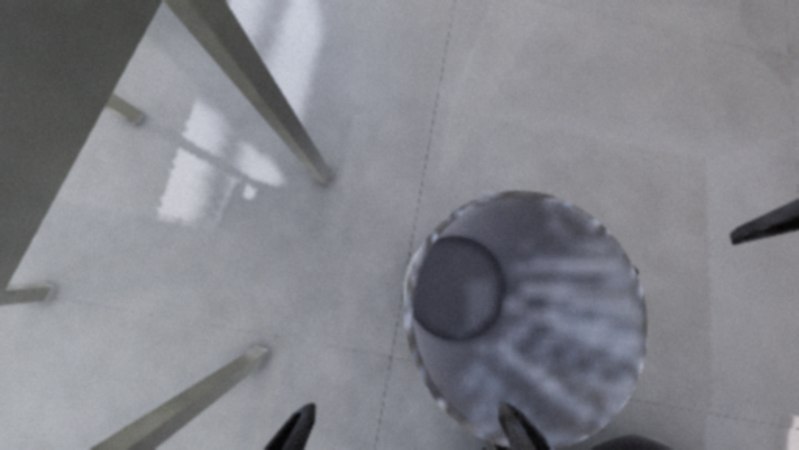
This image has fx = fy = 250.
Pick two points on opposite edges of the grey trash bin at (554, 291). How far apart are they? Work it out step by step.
Real span ~ 22.4 cm
Opposite edges: (404, 319), (647, 319)
Apparent span = 647 - 404 = 243 px
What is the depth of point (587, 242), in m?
0.266
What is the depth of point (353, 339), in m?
0.448
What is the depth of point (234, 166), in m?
0.481
